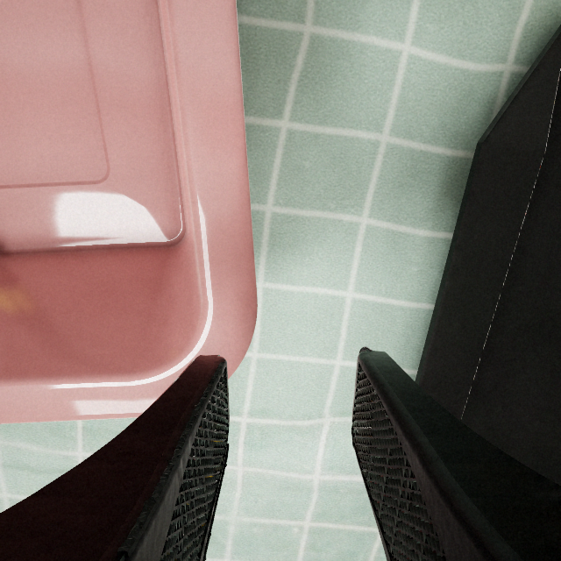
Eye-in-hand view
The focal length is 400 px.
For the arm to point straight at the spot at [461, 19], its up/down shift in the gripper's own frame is 10.3 cm up.
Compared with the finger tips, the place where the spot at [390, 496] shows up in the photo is lower.
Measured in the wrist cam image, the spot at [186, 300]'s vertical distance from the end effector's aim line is 0.3 cm up.
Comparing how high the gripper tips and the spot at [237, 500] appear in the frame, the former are higher.
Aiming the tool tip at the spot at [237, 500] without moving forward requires 2.9 cm to the left and 15.4 cm down.
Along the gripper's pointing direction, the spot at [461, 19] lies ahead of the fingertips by 10.9 cm.
